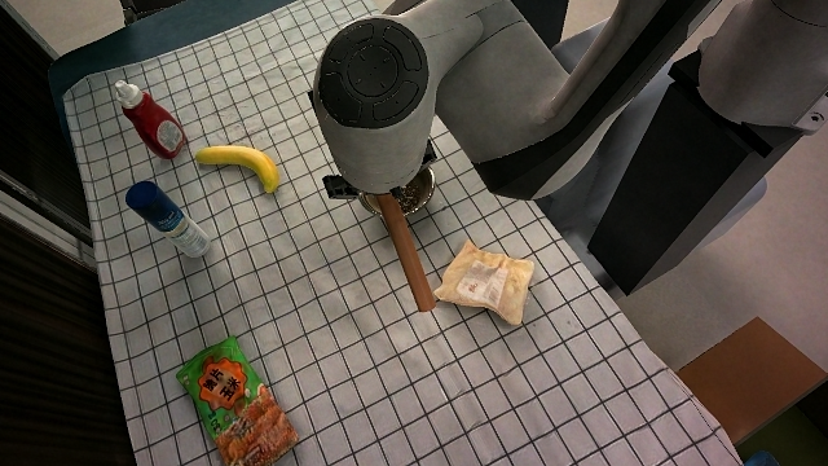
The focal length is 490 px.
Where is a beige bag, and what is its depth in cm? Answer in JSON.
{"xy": [471, 269], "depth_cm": 76.1}
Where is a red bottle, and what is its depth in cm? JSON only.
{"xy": [166, 137], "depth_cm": 91.2}
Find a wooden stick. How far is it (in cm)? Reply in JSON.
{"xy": [391, 205], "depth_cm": 63.8}
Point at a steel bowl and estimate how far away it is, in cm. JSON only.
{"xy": [428, 179], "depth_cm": 83.7}
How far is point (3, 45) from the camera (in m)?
1.31
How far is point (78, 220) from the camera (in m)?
1.47
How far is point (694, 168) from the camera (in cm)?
71.8
